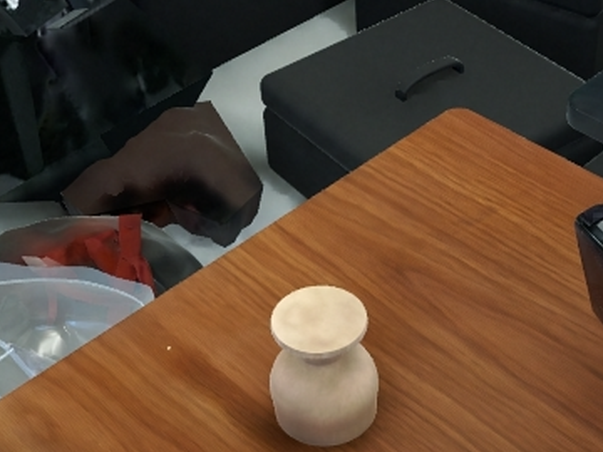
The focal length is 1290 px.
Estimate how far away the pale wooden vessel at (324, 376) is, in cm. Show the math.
Physical span ≈ 7.1 cm
Edge pixels: (324, 286), (324, 446)
Apparent span = 446 − 286 = 160 px
Depth = focal length × physical span ÷ apparent span = 1290 × 7.1 ÷ 160 = 57.2 cm
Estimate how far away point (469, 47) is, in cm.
182.2
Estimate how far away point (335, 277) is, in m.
0.65
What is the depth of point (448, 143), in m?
0.72
